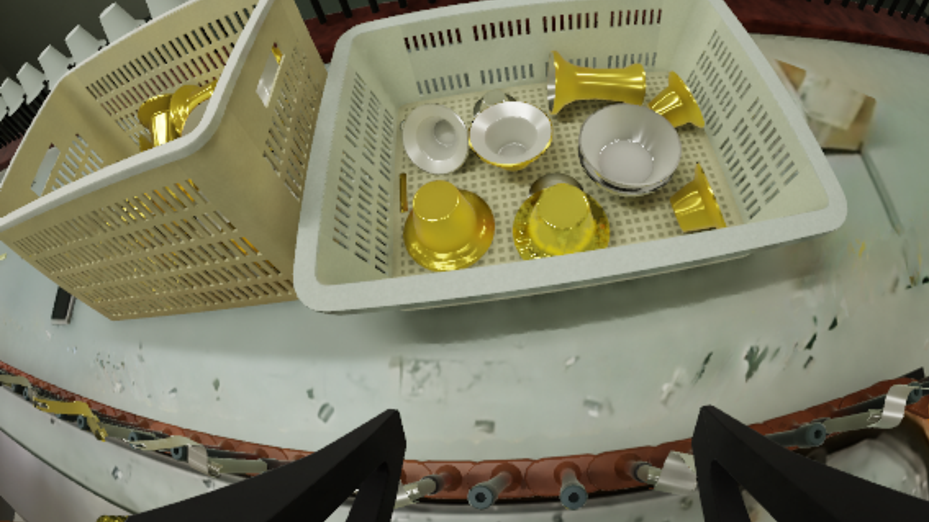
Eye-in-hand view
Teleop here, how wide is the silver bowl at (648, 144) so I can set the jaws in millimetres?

115

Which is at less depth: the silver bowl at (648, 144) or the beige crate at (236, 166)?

beige crate

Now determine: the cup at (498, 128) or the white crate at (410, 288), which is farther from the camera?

cup

